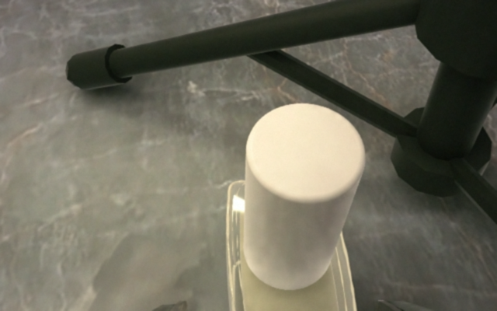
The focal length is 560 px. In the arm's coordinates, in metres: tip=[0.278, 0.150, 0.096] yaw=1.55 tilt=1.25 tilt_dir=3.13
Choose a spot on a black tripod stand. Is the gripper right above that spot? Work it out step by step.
Black tripod stand: pixel (431, 135)
Where the gripper would land: below the image
Gap right in the image: about 0.033 m
Gap up in the image: about 0.034 m
Image right, in the arm's axes = (cos(yaw), sin(yaw)) = (cos(1.55), sin(1.55)) = (0.021, 1.000)
Image up, in the arm's axes = (-sin(yaw), cos(yaw)) = (-1.000, 0.021)
Move = gap right * image right + gap up * image up = 0.033 * (0.021, 1.000) + 0.034 * (-1.000, 0.021) = (-0.033, 0.034) m
New position = tip + move = (0.278, 0.150) + (-0.033, 0.034) = (0.245, 0.184) m
Length of the move = sqrt((-0.033)^2 + 0.034^2) = 0.047 m
Lined up (within 0.02 m)? 0.047 >= 0.02, so no
